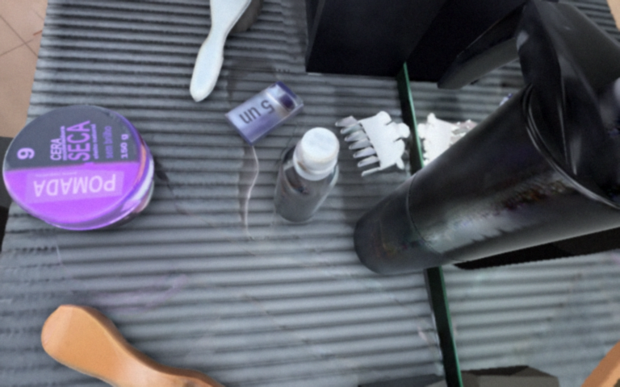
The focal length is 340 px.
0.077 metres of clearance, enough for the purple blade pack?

Yes

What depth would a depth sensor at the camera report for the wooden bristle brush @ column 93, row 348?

Approximately 0.196 metres

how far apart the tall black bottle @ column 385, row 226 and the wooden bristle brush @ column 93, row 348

Approximately 0.183 metres

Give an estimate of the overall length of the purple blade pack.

Approximately 0.058 metres

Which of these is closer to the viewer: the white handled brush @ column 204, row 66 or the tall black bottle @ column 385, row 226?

The tall black bottle

